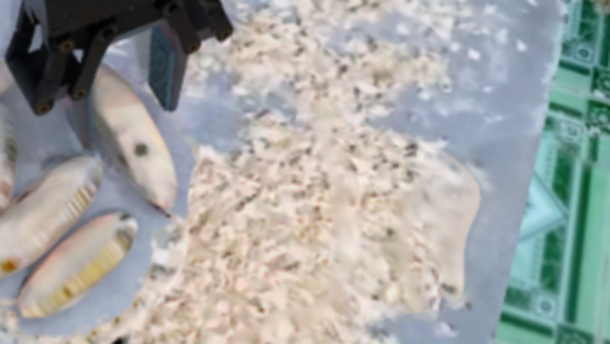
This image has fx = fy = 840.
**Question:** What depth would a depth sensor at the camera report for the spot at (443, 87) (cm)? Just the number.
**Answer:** 57.3

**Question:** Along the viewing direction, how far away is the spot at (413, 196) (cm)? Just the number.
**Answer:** 51.6

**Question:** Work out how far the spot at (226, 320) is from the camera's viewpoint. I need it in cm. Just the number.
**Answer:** 45.5

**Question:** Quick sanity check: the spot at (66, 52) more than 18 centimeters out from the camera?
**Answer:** Yes.

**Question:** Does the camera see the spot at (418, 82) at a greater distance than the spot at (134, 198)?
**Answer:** Yes.

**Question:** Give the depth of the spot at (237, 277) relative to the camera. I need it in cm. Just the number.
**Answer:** 47.0

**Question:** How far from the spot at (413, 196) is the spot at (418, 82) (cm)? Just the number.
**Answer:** 9.3

